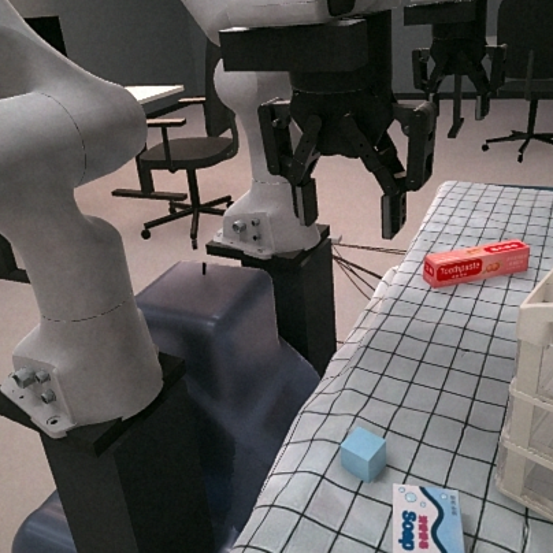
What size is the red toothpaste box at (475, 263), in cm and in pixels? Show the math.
Physical span ~ 18.6 cm
Opposite edges: (423, 273), (529, 254)
Span in pixels = sqrt((529 - 423)**2 + (273 - 254)**2) = 108 px
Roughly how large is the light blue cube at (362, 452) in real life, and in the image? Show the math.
Physical span ~ 4.9 cm
Opposite edges: (344, 440), (383, 466)
Span in pixels = sqrt((383 - 344)**2 + (466 - 440)**2) = 47 px
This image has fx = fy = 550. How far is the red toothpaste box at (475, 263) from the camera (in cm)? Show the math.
Distance from the camera = focal length * physical span / span in pixels = 550 * 18.6 / 108 = 94.7 cm
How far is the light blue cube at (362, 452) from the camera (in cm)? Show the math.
Distance from the camera = focal length * physical span / span in pixels = 550 * 4.9 / 47 = 57.3 cm
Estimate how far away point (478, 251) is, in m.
0.936
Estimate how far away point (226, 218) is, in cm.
110.9
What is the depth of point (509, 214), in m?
1.183
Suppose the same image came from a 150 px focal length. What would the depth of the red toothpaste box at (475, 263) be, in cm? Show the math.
Distance from the camera = focal length * physical span / span in pixels = 150 * 18.6 / 108 = 25.8 cm
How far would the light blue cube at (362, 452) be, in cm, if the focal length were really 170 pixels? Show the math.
Distance from the camera = focal length * physical span / span in pixels = 170 * 4.9 / 47 = 17.7 cm
